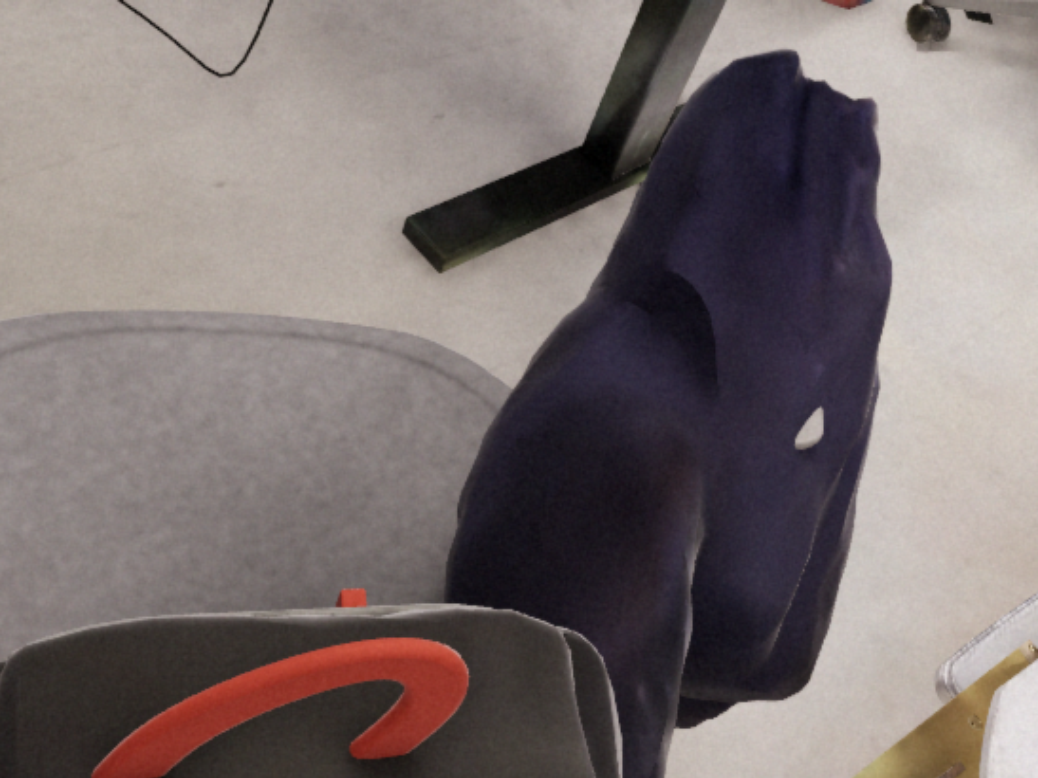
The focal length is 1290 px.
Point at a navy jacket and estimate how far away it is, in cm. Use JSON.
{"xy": [780, 314], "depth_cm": 69.7}
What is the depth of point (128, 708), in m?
0.333
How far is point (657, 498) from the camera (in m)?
0.612
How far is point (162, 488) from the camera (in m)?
0.692
